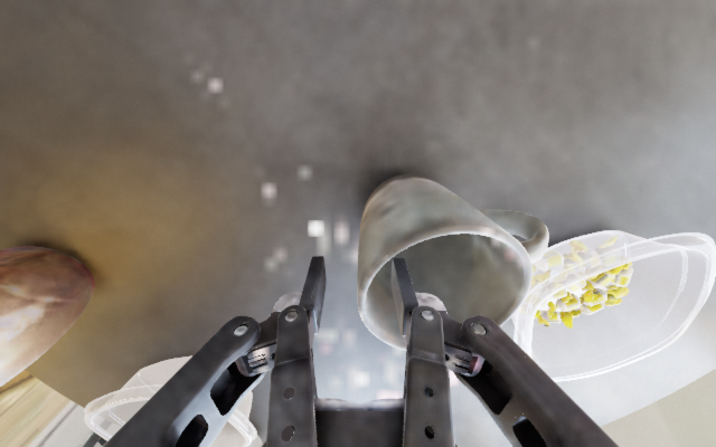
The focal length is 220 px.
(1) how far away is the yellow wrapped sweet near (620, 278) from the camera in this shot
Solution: 0.243 metres
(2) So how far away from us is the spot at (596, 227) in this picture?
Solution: 0.228 metres
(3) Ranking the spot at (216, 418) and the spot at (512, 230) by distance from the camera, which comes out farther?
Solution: The spot at (512, 230)
